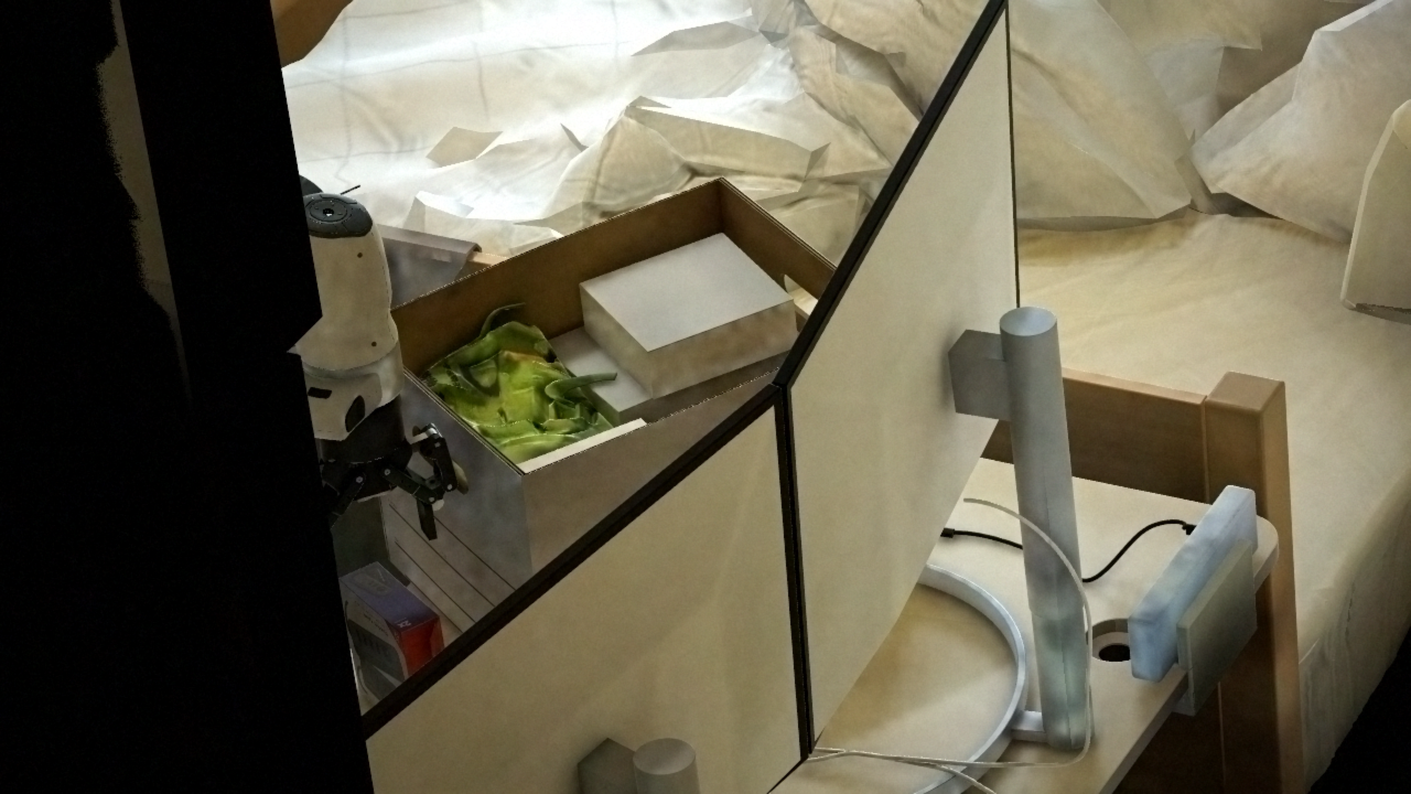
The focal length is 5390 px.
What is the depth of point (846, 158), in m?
5.888
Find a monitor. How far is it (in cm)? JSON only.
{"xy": [959, 352], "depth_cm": 448.1}
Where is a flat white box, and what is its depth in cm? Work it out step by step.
Location: (698, 303)
Opposite edges: (601, 346), (776, 284)
Span in pixels = √((776 − 601)² + (346 − 284)²) = 186 px
Real span ≈ 17.2 cm
Depth = focal length × real span ÷ span in pixels = 5390 × 17.2 ÷ 186 = 498.4 cm
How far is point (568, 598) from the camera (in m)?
4.017
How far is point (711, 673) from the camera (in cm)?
416.2
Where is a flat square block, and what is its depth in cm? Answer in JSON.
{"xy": [1208, 634], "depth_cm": 476.9}
